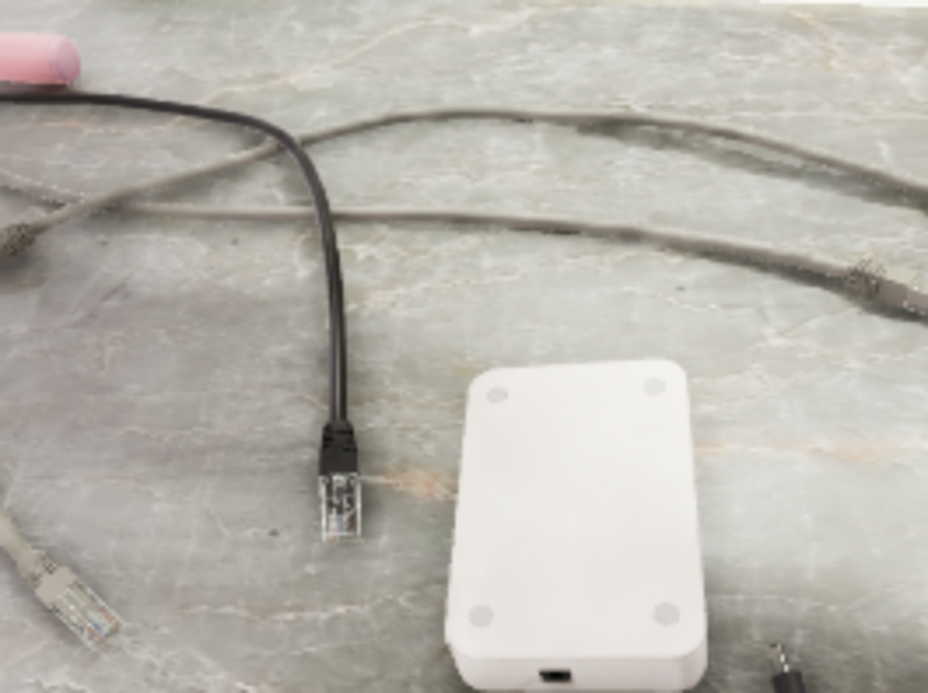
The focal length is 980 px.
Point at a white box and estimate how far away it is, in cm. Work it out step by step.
Position in the image: (604, 495)
Opposite edges: (456, 526), (696, 526)
Span in the image = 696 - 456 = 240 px
Actual span ~ 6.8 cm
Depth = focal length * actual span / span in the image = 980 * 6.8 / 240 = 27.8 cm
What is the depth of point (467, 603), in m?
0.269
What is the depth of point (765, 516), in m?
0.293
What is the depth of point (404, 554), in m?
0.308
